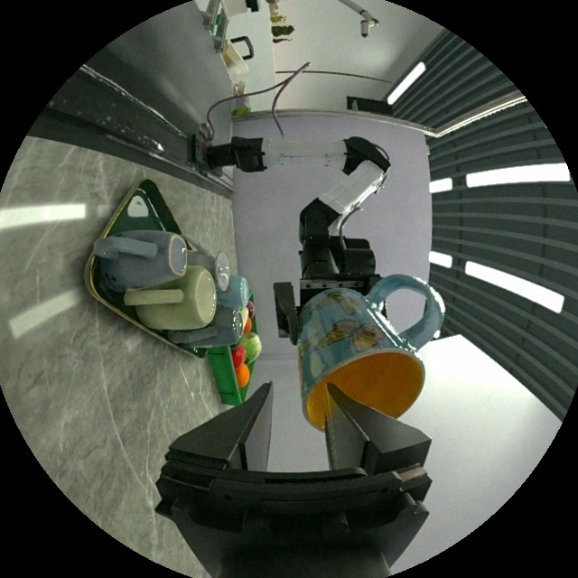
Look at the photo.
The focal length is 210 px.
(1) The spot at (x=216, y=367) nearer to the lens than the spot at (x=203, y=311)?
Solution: no
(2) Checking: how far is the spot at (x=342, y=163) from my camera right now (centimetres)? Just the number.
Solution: 42.7
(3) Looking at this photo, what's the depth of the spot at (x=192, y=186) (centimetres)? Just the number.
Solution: 39.9
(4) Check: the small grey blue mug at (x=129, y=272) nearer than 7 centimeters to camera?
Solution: no
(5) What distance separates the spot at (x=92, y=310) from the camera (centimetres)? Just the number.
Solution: 15.1
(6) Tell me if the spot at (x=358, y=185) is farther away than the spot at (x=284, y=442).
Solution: no
